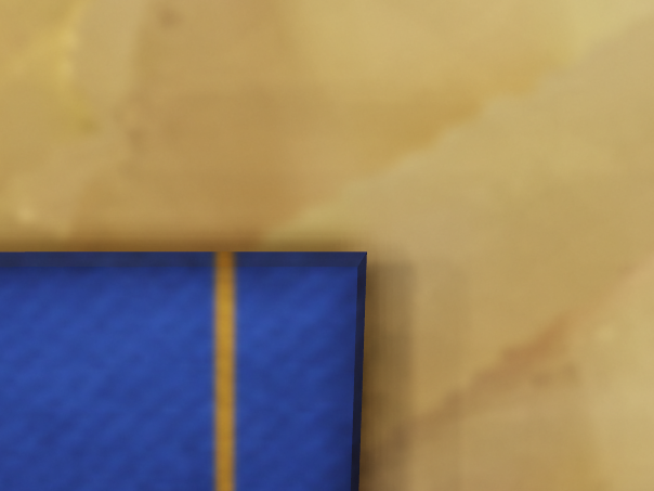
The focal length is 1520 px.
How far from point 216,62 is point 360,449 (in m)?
0.049

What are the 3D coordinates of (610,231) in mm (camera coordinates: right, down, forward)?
(34, -2, 183)

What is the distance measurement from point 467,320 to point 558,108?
0.027m

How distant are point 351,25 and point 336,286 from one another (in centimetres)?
3.0

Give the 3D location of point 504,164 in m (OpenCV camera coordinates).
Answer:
(0.021, -0.009, 0.180)

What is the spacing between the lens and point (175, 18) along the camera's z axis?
0.173 meters

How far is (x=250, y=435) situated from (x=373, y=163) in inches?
1.38

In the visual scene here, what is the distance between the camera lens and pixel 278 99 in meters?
0.176

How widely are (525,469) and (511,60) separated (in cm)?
5.2

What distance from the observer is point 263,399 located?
0.580 ft

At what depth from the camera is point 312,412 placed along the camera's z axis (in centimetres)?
17.8

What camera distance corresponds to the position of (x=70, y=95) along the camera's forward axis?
0.174 m

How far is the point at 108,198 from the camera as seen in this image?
0.585 feet

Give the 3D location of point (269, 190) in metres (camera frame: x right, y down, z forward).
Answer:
(-0.007, -0.006, 0.179)

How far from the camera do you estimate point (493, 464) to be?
0.191m

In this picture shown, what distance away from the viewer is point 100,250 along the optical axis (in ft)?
0.590

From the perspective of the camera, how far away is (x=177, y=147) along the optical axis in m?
0.177
